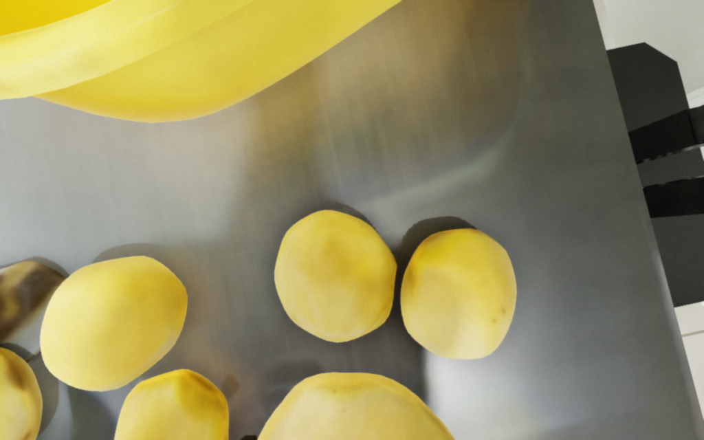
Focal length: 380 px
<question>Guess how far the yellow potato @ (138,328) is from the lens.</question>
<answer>0.122 m</answer>
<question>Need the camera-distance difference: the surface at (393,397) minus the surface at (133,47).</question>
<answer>0.020 m</answer>
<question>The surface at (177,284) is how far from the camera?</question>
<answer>0.137 m</answer>
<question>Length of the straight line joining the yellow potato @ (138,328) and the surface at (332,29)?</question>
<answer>0.109 m</answer>
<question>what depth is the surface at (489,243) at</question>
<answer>0.130 m</answer>
